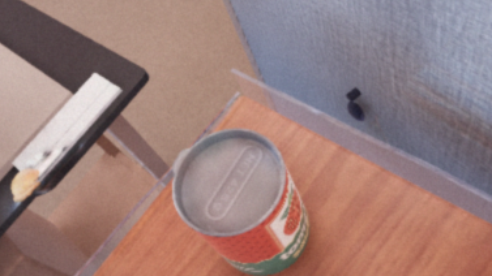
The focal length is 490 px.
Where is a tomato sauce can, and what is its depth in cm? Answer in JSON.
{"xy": [246, 212], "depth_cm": 26.6}
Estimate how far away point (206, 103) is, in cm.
134.0
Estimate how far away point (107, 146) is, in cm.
110.8
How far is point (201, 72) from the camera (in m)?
1.405
